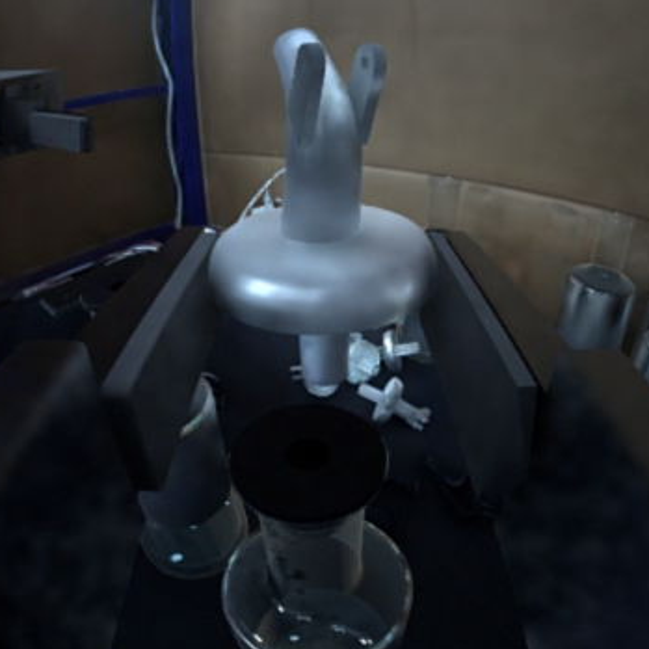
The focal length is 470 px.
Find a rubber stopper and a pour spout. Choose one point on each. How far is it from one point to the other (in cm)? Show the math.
Rubber stopper: at (304, 463), depth ≈ 10.1 cm
Pour spout: at (341, 283), depth ≈ 5.6 cm
Gap in the image plane ≈ 3.7 cm
Depth gap = 10.1 - 5.6 = 4.5 cm
Total distance = √(gap in the image plane² + depth gap²) = √(3.7² + 4.5²) = 5.8 cm
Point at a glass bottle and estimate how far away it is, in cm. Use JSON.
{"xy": [330, 590], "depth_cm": 10.3}
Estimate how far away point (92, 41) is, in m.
0.524
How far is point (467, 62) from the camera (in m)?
0.352
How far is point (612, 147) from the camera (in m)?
0.301
